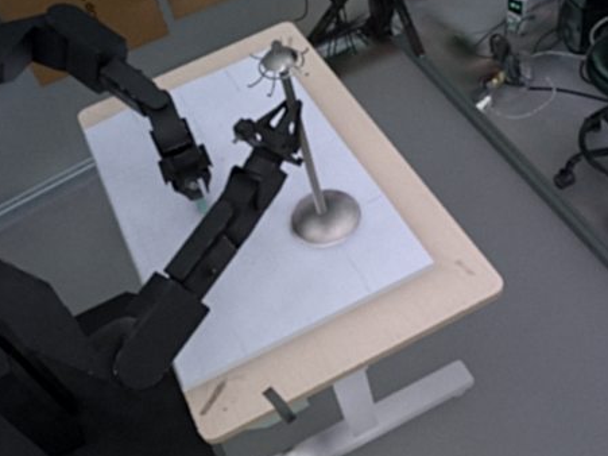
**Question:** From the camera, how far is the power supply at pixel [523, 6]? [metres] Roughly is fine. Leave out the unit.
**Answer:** 2.6

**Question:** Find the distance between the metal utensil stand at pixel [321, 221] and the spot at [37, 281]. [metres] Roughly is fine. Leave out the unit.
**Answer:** 0.6

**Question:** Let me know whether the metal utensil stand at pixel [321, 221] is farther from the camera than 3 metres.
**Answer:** no

